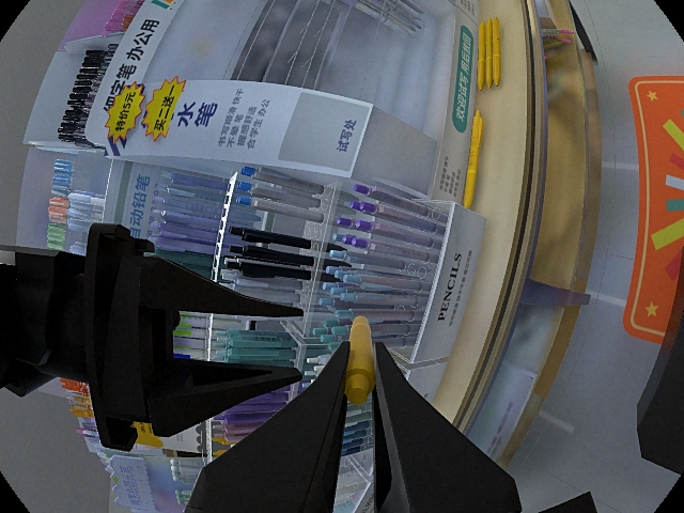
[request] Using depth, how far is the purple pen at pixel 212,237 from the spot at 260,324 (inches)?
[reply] Somewhere around 4.8 in.
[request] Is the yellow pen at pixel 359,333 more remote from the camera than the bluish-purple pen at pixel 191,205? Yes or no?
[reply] no
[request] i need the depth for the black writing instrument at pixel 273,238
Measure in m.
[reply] It's about 0.284 m away.
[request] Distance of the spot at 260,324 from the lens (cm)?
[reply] 33.3 cm from the camera.
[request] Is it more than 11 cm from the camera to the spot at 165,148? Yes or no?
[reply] yes
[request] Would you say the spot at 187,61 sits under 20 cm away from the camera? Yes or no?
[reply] no
